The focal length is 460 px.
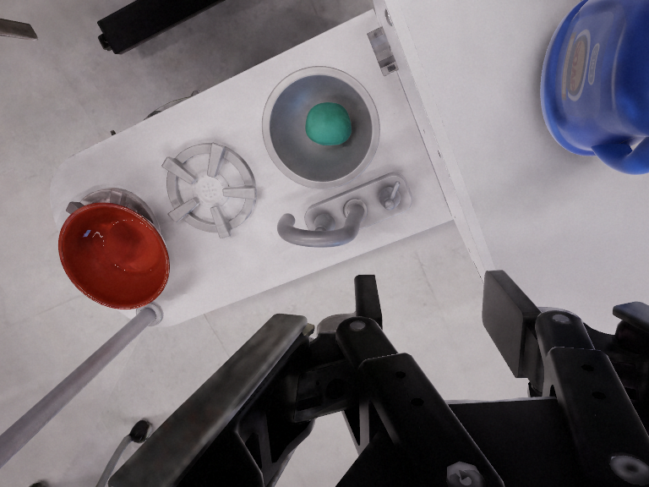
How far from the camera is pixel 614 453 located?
7.0cm

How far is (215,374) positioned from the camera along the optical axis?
0.098 metres

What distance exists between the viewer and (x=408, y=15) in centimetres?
23.9

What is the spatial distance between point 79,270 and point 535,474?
730 millimetres

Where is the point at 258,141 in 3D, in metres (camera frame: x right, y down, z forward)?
(-0.093, -0.144, 0.658)

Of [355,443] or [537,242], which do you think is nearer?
[355,443]

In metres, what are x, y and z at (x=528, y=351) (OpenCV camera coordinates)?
(0.059, 0.031, 0.128)

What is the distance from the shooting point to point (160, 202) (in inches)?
27.94

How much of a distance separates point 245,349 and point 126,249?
0.667 meters

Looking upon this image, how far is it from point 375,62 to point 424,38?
382 mm

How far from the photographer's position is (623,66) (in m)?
0.153

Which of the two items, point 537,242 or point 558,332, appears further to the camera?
point 537,242

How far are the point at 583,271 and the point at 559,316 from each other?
0.178 m

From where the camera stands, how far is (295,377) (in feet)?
0.377

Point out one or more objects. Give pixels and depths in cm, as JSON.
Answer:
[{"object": "green ball", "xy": [334, 130], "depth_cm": 64.3}, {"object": "red bowl", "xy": [100, 258], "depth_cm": 71.4}, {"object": "faucet spout", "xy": [284, 226], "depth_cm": 54.1}]

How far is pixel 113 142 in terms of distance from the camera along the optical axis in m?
0.688

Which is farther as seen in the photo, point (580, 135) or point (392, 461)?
point (580, 135)

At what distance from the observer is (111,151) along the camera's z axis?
69.3 centimetres
